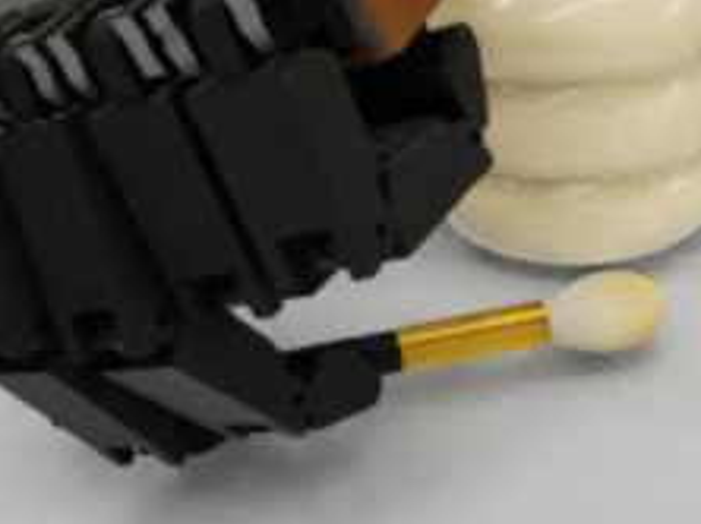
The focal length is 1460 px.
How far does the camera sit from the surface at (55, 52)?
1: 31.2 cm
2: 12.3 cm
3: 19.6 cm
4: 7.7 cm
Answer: 1
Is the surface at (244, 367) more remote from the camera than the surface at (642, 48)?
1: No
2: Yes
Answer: 1
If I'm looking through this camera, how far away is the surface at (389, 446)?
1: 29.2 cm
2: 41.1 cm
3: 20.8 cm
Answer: 2
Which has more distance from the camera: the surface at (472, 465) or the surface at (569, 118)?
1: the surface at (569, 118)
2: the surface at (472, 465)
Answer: 1
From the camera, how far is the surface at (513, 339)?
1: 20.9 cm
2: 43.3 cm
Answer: 2
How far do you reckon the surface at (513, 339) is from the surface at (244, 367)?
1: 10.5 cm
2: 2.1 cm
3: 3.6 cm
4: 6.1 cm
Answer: 1
